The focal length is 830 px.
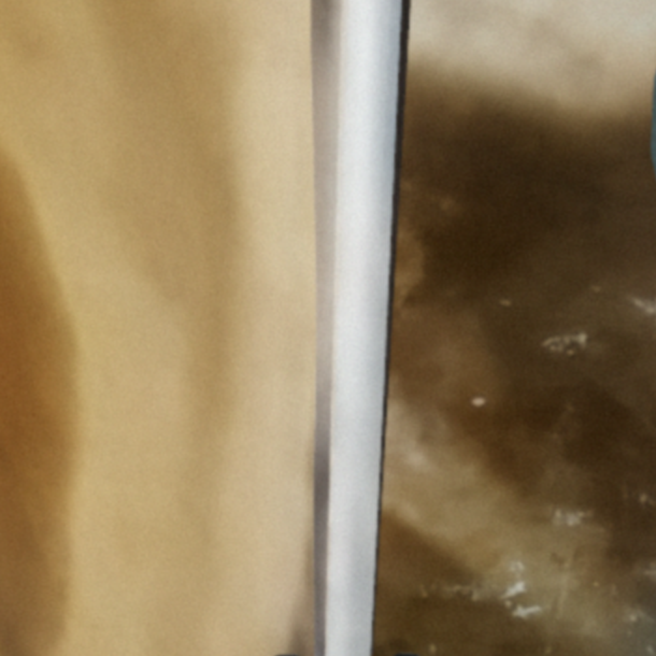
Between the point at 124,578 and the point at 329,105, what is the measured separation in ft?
0.263

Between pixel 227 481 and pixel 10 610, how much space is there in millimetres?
50

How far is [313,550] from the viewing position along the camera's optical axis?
0.392 feet

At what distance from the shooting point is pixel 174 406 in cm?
12.2

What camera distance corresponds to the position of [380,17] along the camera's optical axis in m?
0.085

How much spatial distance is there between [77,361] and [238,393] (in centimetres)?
2.6

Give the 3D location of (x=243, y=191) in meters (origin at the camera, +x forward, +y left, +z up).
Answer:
(0.111, 0.011, 0.018)

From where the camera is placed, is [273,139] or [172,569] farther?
[172,569]

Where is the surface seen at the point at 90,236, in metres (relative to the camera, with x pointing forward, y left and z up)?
(0.119, 0.034, 0.013)

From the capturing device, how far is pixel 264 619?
0.126m

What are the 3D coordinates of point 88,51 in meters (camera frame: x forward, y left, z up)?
(0.113, 0.033, 0.037)

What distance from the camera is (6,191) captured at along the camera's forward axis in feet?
0.395

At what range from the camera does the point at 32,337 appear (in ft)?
0.410

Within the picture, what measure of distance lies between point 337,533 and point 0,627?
0.251ft

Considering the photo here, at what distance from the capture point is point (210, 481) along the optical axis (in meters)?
0.123

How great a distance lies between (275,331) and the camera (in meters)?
0.115

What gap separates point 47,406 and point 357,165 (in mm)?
68

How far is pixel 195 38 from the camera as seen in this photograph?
0.350ft
